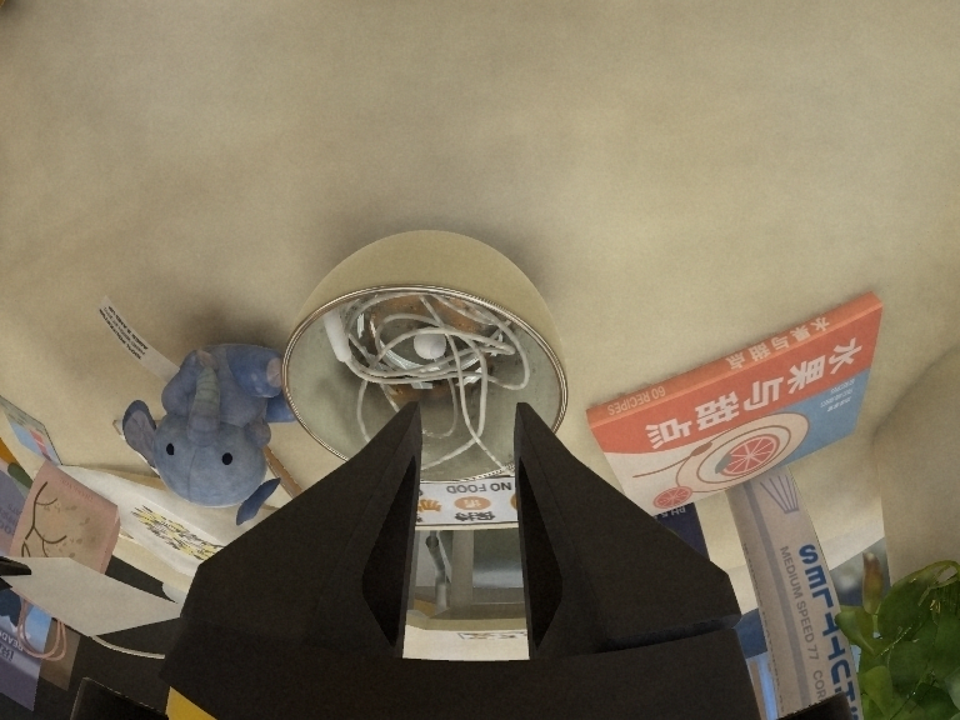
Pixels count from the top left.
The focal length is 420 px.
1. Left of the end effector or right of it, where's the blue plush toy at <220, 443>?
left
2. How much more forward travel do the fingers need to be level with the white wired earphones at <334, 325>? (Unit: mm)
41mm
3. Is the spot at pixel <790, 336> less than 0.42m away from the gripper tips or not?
yes
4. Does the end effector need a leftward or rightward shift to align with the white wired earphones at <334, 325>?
left
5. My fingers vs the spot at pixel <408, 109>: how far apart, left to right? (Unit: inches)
left 0.9in
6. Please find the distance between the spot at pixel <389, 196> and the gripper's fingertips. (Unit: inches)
4.1in
